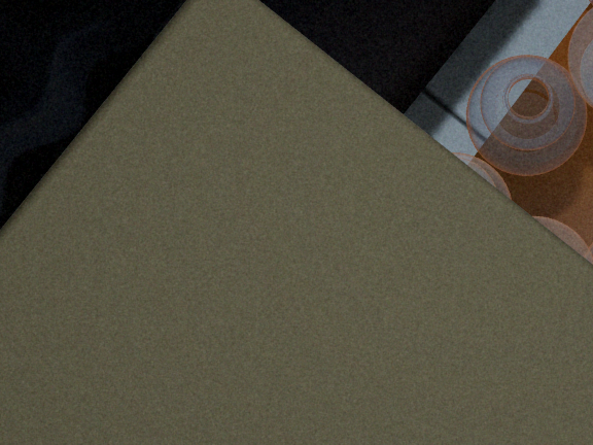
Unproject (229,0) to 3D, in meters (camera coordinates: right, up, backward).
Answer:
(-0.031, 0.100, -1.235)

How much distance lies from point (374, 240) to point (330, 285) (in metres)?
0.028

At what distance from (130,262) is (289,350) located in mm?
82

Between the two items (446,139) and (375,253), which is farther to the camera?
(446,139)

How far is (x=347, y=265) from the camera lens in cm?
122.0

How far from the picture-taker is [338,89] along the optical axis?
122.8cm

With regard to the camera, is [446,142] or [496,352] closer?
[496,352]

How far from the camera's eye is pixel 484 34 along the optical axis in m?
2.611

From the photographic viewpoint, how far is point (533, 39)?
260.7cm

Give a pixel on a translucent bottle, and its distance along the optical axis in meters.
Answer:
(500, 110), 2.184 meters

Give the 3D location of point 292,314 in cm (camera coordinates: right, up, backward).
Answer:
(-0.2, -4.1, -121.9)

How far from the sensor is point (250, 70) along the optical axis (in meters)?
1.232

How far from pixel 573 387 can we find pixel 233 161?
18.3cm

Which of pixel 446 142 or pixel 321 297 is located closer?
pixel 321 297

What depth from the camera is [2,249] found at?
1232 mm

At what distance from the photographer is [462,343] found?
121.3 centimetres

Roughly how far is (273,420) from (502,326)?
0.362ft

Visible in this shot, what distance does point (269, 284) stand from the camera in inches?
48.09
